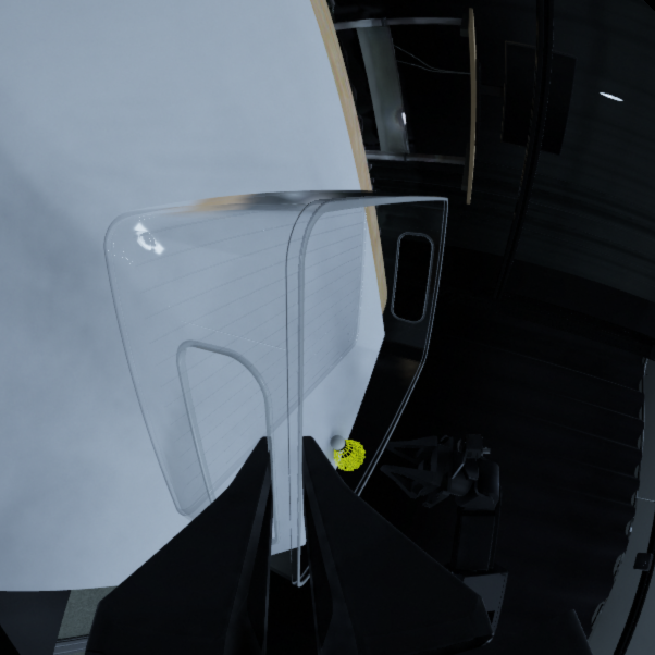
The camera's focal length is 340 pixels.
Pixel 225,71 and pixel 53,229: which of them is farther from the lens?
Options: pixel 225,71 | pixel 53,229
pixel 225,71
Find the distance between pixel 654,347 and the camera.
Options: 642 millimetres | 1097 millimetres
1097 millimetres
How much distance separates the camera from pixel 245,472?
Options: 129 millimetres | 391 millimetres | 75 millimetres | 225 millimetres
75 millimetres
Work out how far pixel 83,454 is from the camera's viewpoint.
Options: 407 millimetres | 237 millimetres | 137 millimetres
137 millimetres
Which is nearest the camera out of pixel 215,518 and pixel 437,305?
Options: pixel 437,305 | pixel 215,518
pixel 215,518
For the log: distance between pixel 215,518 and pixel 245,472?
20 millimetres.
